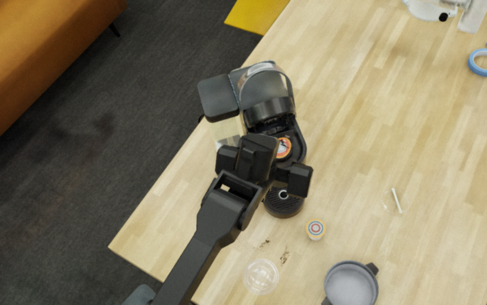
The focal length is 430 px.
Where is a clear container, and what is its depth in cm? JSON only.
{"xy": [403, 188], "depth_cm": 116.5}
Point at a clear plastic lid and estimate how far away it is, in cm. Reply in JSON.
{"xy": [266, 277], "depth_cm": 107.9}
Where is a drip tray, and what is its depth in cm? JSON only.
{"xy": [300, 207], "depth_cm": 116.1}
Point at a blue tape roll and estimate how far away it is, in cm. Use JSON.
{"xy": [476, 68], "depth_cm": 133.3}
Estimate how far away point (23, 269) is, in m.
1.948
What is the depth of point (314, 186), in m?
1.216
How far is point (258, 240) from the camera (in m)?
1.154
